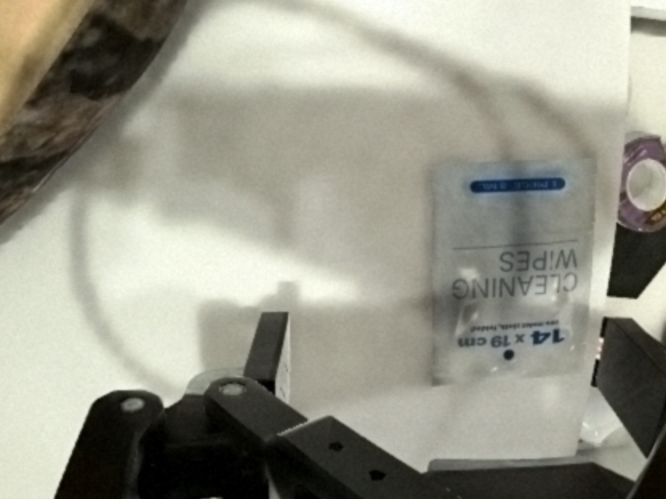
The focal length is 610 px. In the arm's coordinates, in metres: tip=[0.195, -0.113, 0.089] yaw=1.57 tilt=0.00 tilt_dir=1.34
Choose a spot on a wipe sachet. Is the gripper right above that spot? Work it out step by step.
Wipe sachet: at (521, 309)
Spot straight below the gripper: (429, 280)
Gap right in the image ≈ 0.033 m
Gap up in the image ≈ -0.009 m
Image right, in the arm's axes = (cos(yaw), sin(yaw)) = (cos(1.57), sin(1.57)) = (0.001, 1.000)
Image up, in the arm's axes = (-sin(yaw), cos(yaw)) = (-1.000, 0.001)
Move = gap right * image right + gap up * image up = 0.033 * (0.001, 1.000) + (-0.009) * (-1.000, 0.001) = (0.009, 0.033) m
Target = tip + move = (0.195, -0.113) + (0.009, 0.033) = (0.204, -0.080) m
Distance to move = sqrt(0.009^2 + 0.033^2) = 0.034 m
Lined up (within 0.02 m)? 0.034 >= 0.02, so no
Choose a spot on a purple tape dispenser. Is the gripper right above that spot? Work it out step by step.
Purple tape dispenser: at (658, 208)
Spot straight below the gripper: (429, 280)
Gap right in the image ≈ 0.152 m
Gap up in the image ≈ 0.001 m
Image right, in the arm's axes = (cos(yaw), sin(yaw)) = (cos(1.57), sin(1.57)) = (0.001, 1.000)
Image up, in the arm's axes = (-sin(yaw), cos(yaw)) = (-1.000, 0.001)
Move = gap right * image right + gap up * image up = 0.152 * (0.001, 1.000) + 0.001 * (-1.000, 0.001) = (-0.001, 0.152) m
Target = tip + move = (0.195, -0.113) + (-0.001, 0.152) = (0.194, 0.039) m
Distance to move = sqrt((-0.001)^2 + 0.152^2) = 0.152 m
Lined up (within 0.02 m)? 0.152 >= 0.02, so no
